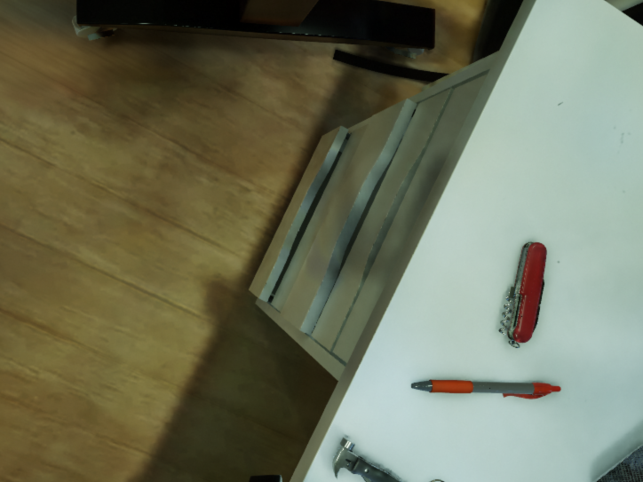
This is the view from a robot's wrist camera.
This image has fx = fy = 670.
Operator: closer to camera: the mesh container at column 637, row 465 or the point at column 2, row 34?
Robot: Going with the mesh container at column 637, row 465.
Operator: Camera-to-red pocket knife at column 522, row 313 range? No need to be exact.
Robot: That's 59 cm.
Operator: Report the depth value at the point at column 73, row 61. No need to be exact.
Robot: Roughly 121 cm.
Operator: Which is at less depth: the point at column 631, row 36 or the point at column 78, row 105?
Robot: The point at column 631, row 36, it seems.
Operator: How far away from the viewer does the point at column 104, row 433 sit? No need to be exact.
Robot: The point at column 104, row 433 sits about 124 cm away.
